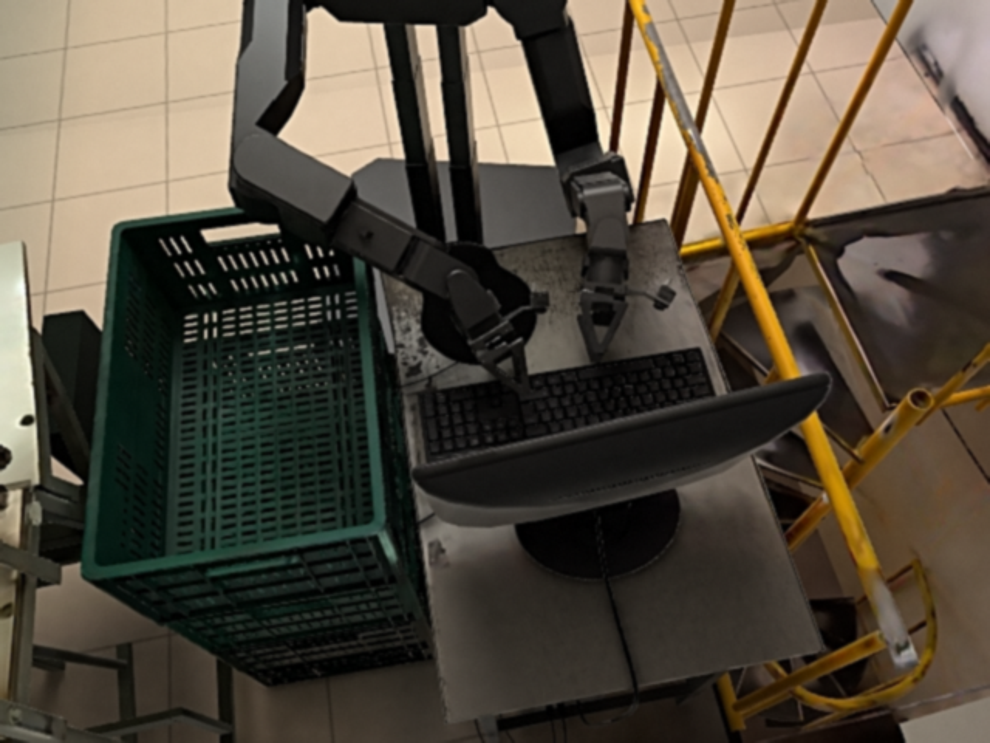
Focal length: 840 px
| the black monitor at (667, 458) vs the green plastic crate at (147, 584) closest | black monitor |
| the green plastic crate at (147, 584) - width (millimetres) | 436 |
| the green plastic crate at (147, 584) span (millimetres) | 643 |
